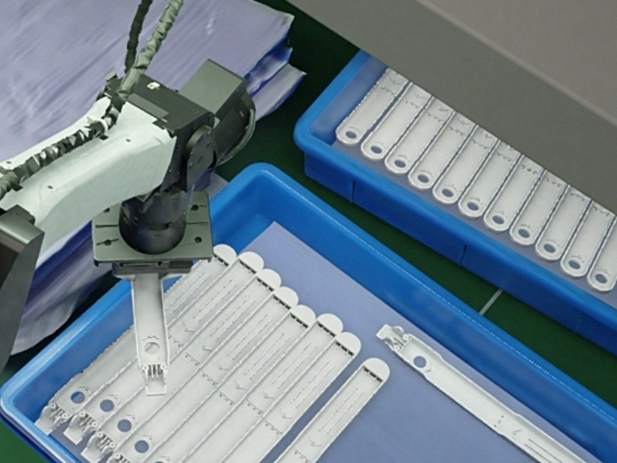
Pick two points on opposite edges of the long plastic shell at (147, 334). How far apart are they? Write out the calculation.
Actual size ≈ 2.8 cm
Opposite edges: (135, 335), (167, 333)
Size in pixels = √((167 - 135)² + (335 - 333)²) = 32 px
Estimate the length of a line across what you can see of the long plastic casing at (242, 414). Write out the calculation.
Actual size ≈ 2.9 cm
Opposite edges: (234, 406), (255, 427)
Size in pixels = √((255 - 234)² + (427 - 406)²) = 30 px
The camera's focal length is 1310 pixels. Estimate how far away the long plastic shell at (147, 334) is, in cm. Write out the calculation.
Distance from the camera = focal length · actual size / size in pixels = 1310 · 2.8 / 32 = 114.6 cm
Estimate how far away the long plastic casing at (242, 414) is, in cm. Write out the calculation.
Distance from the camera = focal length · actual size / size in pixels = 1310 · 2.9 / 30 = 126.6 cm
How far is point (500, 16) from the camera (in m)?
0.56
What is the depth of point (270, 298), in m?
1.31
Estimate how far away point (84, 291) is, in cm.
127.0
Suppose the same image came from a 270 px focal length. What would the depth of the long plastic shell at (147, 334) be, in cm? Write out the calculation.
Distance from the camera = focal length · actual size / size in pixels = 270 · 2.8 / 32 = 23.6 cm
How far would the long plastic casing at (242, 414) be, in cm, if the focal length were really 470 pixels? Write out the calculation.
Distance from the camera = focal length · actual size / size in pixels = 470 · 2.9 / 30 = 45.4 cm
